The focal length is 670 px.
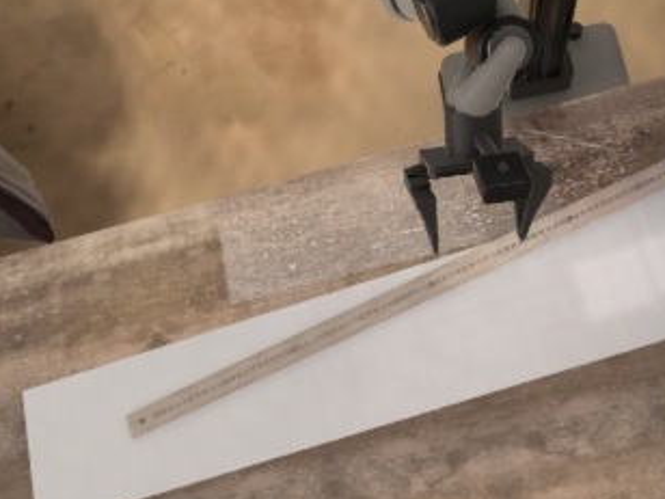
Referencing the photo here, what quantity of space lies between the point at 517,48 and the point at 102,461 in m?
0.729

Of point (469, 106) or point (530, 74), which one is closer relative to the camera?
point (469, 106)

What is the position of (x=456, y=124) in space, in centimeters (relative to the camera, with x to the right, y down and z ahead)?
(11.7, -11.7, 62.5)

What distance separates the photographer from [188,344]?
933 millimetres

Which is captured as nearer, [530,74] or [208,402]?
[208,402]

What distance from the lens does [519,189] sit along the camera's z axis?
559 mm

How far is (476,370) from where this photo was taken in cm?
84.2

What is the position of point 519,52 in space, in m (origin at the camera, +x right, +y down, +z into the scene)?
(0.164, -0.171, 0.579)

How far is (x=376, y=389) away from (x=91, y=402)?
391 millimetres

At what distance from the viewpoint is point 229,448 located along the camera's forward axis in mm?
880

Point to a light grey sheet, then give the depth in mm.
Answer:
[482, 338], 851 mm

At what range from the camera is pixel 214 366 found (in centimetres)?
91.6

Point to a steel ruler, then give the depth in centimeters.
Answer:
[478, 266], 87.6 centimeters

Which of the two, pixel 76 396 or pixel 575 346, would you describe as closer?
pixel 575 346

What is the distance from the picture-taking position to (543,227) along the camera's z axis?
0.872 m

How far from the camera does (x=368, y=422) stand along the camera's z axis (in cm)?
85.2

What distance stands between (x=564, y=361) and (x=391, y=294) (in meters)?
0.234

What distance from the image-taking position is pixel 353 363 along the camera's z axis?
34.53 inches

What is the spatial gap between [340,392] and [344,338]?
2.74 inches
